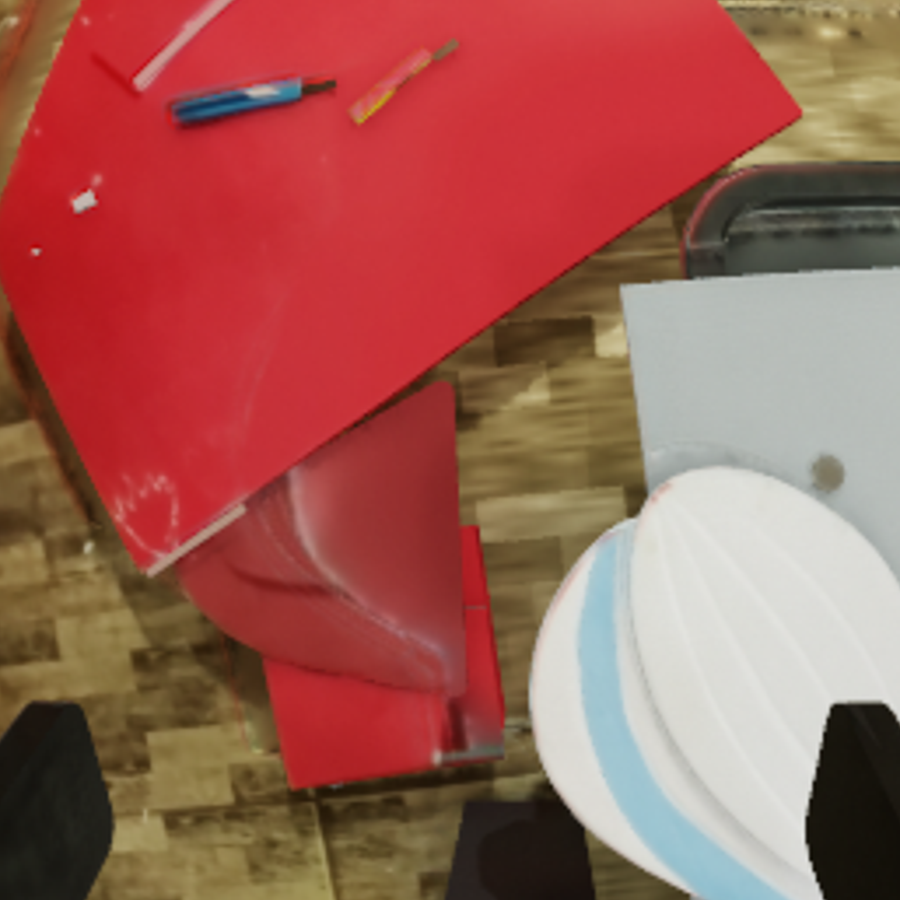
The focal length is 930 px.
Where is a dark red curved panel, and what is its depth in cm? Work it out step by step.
Position in the image: (358, 572)
Edge pixels: (189, 552), (461, 538)
Size in pixels = sqrt((461 - 189)^2 + (552 - 538)^2) = 272 px
Physical size: about 29.0 cm
Distance from the camera = focal length * physical size / size in pixels = 930 * 29.0 / 272 = 99.2 cm
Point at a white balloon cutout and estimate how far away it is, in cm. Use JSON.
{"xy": [572, 698], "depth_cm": 55.3}
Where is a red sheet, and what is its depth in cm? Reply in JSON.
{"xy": [260, 278], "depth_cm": 89.2}
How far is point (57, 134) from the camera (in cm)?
88.2
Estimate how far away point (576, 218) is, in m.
0.89
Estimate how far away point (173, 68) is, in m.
0.88
